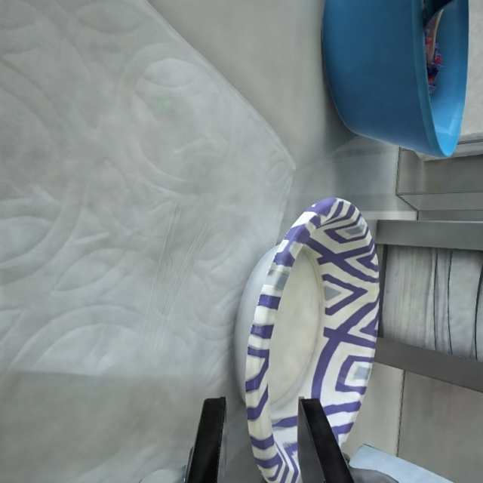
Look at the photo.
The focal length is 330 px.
To grasp point (278,63), the jaws have to slide right.
In the wrist camera view, aligning the jaws with point (295,72) takes a move of 27 millimeters to the right and 154 millimeters up.
Measured from the fingertips, point (211,135) is 111 millimeters away.
Looking down the gripper's axis, the fingertips are behind point (278,63) by 95 millimeters.
Ignoring sideways offset, point (295,72) is ahead of the fingertips along the gripper's axis by 109 millimeters.
